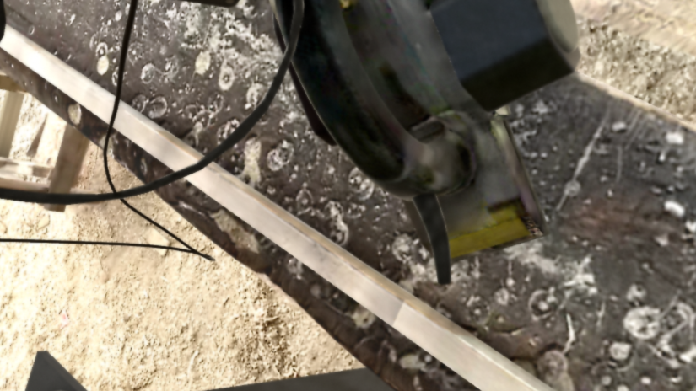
Looking at the thin pale wood strip at (505, 388) and pixel (72, 45), the one further back is pixel (72, 45).
The real-world distance between the thin pale wood strip at (505, 388) and pixel (476, 213) is approximately 0.133 m.
Ranking pixel (360, 83) and pixel (149, 66) by depth, the farther comes out as pixel (149, 66).
The distance between the lens and pixel (454, 236) is 0.520 m.
